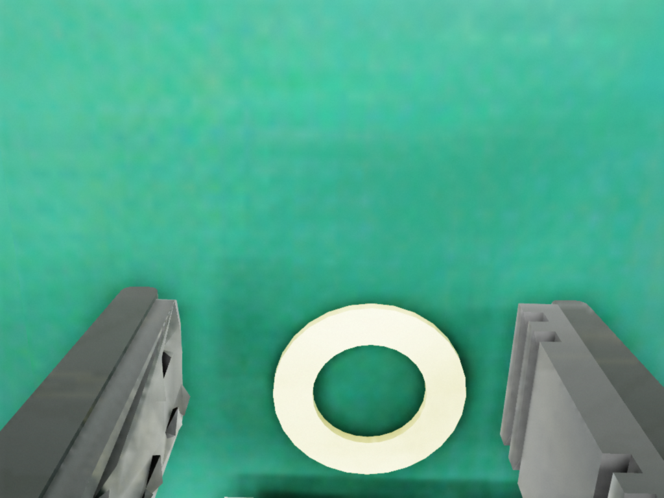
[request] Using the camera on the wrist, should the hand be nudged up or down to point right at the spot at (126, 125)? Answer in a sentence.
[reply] That's a move up.
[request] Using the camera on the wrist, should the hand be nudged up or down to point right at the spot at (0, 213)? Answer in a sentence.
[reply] That's a move up.
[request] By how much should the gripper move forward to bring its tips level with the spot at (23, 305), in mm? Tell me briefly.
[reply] 9 mm forward.
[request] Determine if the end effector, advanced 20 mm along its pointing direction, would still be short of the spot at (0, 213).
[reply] Nope
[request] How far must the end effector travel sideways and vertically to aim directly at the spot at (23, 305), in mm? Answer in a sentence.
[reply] Shift 39 mm to the left and 2 mm up.
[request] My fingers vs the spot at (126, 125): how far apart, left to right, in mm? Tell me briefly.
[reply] Maybe 24 mm to the left.
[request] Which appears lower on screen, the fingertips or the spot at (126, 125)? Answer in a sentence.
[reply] In the picture, the fingertips appear lower than the spot at (126, 125).
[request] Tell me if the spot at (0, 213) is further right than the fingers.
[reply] Nope
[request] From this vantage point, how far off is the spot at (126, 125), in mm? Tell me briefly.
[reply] Roughly 75 mm.
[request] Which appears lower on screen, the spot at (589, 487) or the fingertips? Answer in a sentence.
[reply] In the camera image, the spot at (589, 487) appears lower than the fingertips.
